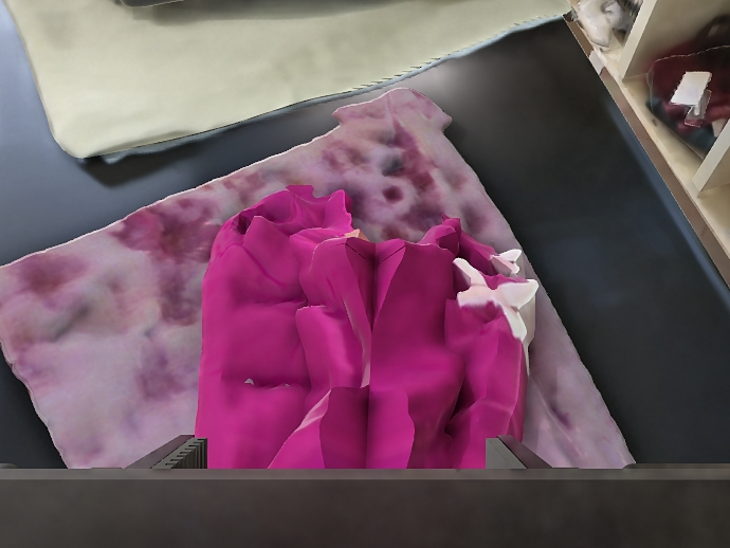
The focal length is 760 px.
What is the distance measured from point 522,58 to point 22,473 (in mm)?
386

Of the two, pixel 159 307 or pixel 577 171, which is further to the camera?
pixel 577 171

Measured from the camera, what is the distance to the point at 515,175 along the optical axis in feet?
1.229

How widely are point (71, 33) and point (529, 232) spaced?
0.277 m

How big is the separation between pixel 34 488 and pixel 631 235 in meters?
0.323

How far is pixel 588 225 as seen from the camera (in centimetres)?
35.8

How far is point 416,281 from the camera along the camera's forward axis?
0.922ft

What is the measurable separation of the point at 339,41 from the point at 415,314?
20.6 cm

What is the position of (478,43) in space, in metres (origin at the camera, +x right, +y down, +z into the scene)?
(0.064, -0.129, 0.426)

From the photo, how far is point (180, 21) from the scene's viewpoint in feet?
1.417

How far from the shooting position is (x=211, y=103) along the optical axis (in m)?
0.398

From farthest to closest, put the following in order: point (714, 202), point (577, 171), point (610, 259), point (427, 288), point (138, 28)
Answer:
point (714, 202) → point (138, 28) → point (577, 171) → point (610, 259) → point (427, 288)

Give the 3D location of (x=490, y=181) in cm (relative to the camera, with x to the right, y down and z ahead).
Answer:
(6.1, -4.5, 37.3)

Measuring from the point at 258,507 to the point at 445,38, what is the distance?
0.391m

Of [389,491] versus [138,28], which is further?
[138,28]

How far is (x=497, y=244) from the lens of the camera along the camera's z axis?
335 millimetres

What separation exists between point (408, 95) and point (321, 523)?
13.40 inches

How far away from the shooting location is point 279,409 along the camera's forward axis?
284mm

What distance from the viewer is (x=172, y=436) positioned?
0.288 meters

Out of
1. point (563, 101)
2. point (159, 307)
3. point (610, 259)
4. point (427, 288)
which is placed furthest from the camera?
point (563, 101)

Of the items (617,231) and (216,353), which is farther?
(617,231)

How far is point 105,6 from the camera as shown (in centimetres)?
44.0

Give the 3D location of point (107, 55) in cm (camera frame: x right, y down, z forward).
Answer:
(-14.1, -12.0, 41.8)
